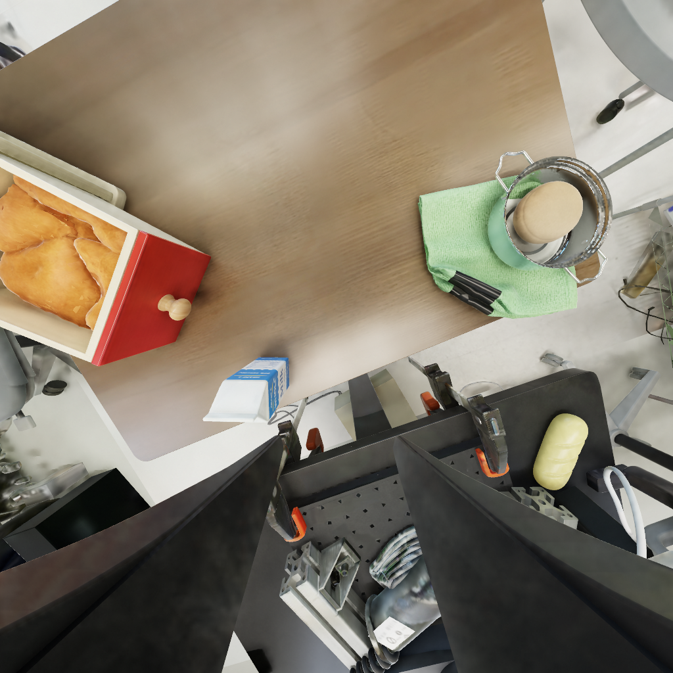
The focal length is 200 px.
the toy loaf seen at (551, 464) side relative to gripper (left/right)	Right
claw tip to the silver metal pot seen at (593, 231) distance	29.8 centimetres
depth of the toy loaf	24.2 centimetres
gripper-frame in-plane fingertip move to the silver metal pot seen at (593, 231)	Right: 24.2 centimetres / up: 8.9 centimetres
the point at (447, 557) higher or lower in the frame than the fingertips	Lower
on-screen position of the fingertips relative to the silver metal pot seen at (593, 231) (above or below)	Below
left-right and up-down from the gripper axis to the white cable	Right: 21.6 centimetres / down: 7.5 centimetres
